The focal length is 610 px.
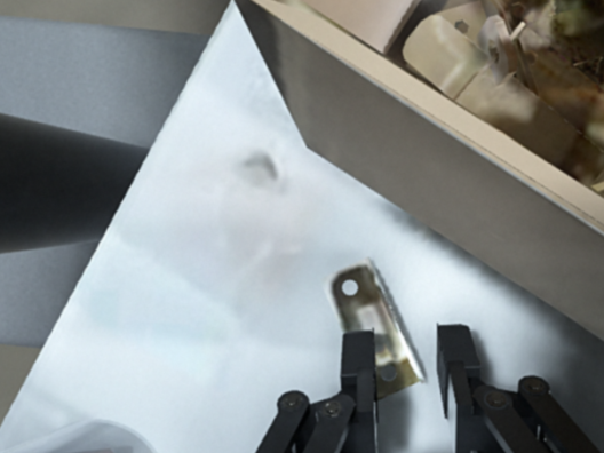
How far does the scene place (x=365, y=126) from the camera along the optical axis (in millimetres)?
85

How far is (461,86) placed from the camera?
16.0 centimetres

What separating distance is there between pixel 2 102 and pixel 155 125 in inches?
8.87

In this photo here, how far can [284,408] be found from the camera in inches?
5.76

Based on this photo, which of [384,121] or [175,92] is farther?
[175,92]

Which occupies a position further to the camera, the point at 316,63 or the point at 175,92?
the point at 175,92

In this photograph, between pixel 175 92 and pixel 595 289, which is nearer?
pixel 595 289

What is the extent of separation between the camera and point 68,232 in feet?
2.10

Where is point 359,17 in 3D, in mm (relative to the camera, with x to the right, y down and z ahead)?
(12, -42, 119)

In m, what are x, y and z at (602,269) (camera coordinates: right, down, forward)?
(0.041, 0.006, 0.079)

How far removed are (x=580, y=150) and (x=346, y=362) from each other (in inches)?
3.29

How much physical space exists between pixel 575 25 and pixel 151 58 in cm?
80.5

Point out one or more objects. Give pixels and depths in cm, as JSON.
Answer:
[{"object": "metal bracket", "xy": [390, 343], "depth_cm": 18.3}]

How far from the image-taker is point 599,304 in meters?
0.10

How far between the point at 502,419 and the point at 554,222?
0.08 m

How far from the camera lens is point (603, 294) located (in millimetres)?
90

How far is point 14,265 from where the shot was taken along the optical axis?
922 millimetres

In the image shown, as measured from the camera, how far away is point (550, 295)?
4.46 inches
